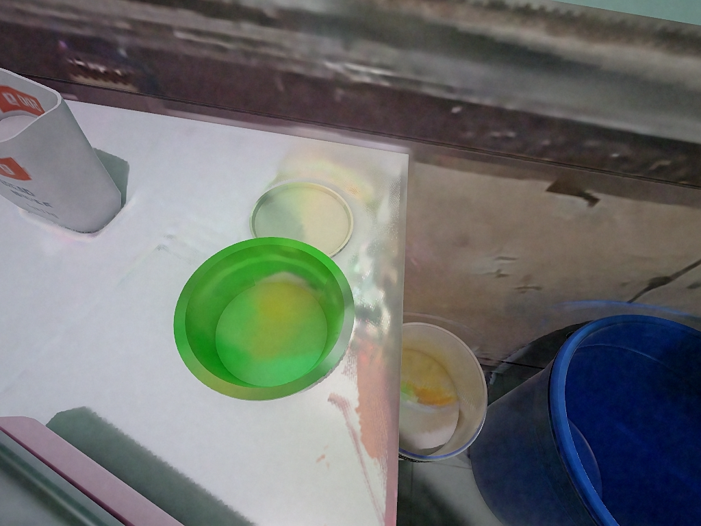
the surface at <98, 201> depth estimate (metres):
0.406
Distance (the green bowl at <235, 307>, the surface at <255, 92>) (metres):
0.304
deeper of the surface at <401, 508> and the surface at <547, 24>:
surface at <401, 508>
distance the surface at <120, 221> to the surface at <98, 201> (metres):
0.034
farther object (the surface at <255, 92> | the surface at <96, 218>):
surface at <255, 92>
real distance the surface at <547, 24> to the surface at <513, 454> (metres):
0.846
